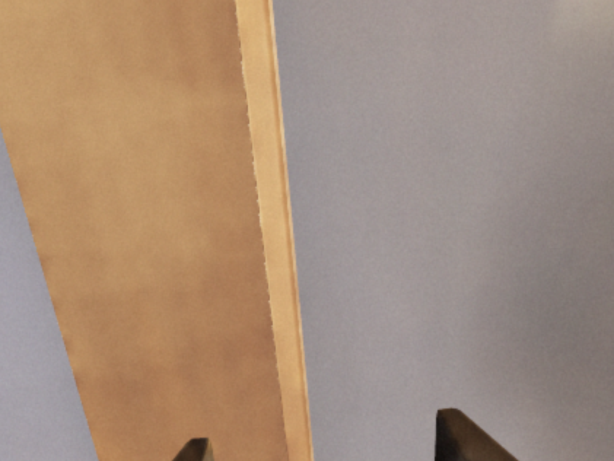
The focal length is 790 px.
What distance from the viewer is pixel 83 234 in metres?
0.144

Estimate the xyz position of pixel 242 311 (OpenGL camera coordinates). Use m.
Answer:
(-0.013, -0.016, -0.154)

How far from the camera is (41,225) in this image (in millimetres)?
143

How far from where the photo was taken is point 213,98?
13.4 centimetres

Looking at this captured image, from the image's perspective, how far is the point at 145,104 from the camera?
134 millimetres

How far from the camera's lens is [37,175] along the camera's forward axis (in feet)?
0.455

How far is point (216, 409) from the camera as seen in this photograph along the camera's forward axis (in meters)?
0.165

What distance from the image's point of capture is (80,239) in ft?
0.475

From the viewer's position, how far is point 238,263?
14.9 cm

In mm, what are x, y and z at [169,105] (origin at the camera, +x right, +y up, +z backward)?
(-23, 21, -134)

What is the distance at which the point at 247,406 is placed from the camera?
0.165 metres

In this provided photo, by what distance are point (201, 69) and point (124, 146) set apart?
0.019 metres

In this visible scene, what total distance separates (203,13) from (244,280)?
0.049 m

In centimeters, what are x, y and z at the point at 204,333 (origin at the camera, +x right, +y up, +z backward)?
(-2.0, -2.1, -15.6)

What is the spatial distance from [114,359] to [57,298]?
0.017 m
